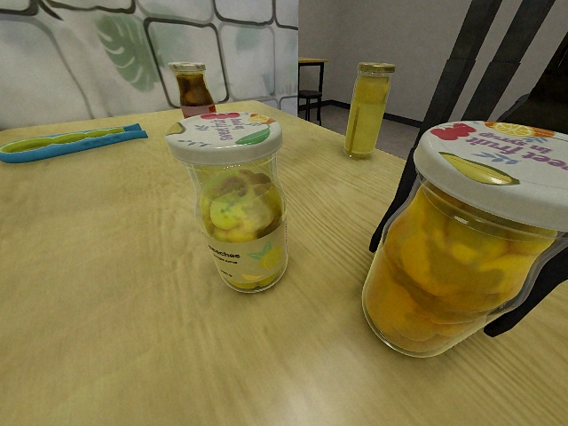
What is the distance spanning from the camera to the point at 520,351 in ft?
0.407

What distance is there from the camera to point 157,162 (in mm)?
363

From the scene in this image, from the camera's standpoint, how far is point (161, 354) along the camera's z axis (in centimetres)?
14.5

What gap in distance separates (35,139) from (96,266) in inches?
15.26

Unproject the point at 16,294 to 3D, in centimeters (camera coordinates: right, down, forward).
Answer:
(-21.1, 6.5, 18.8)

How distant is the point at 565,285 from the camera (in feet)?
0.510

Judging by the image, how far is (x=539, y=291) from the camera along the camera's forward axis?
7.3 cm

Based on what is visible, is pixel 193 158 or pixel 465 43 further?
pixel 465 43

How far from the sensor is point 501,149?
0.058m

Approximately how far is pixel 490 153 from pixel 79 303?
26.9 centimetres

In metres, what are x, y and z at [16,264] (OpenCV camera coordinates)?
(-0.238, 0.046, 0.212)

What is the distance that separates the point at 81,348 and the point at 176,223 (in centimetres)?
12.3

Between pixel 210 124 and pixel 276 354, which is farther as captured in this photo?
pixel 276 354

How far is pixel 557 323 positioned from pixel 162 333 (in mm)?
301

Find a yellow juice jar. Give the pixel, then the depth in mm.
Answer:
[366,109], 304 mm

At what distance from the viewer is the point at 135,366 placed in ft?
0.462

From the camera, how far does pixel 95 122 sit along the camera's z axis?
1.745 feet

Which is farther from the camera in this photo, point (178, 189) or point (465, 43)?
point (465, 43)
